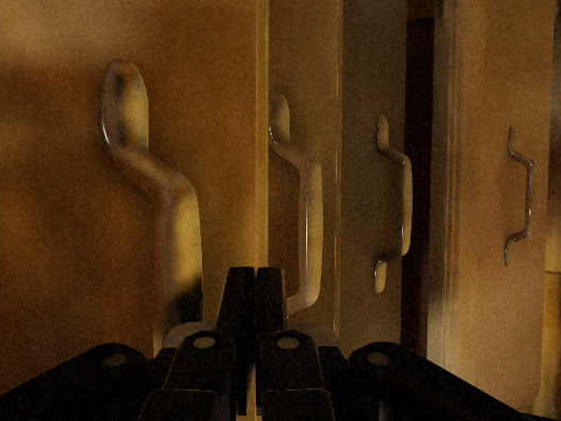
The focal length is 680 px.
Question: How far does the surface at <349, 314> lie from the point of view of this shot in centimeters? Round it. Leave out the unit.
Answer: 47

Question: What's the depth to the surface at <67, 141> in centimeters? Round it. Leave out the unit.
Answer: 17

Question: For this image, is the camera closer to the surface at <303, 44> or not, when compared with the surface at <100, 57>? (Y/N)
Answer: N

Question: What depth does the camera see the surface at <84, 27> at in centimeters? Round it. Leave out the unit.
Answer: 17

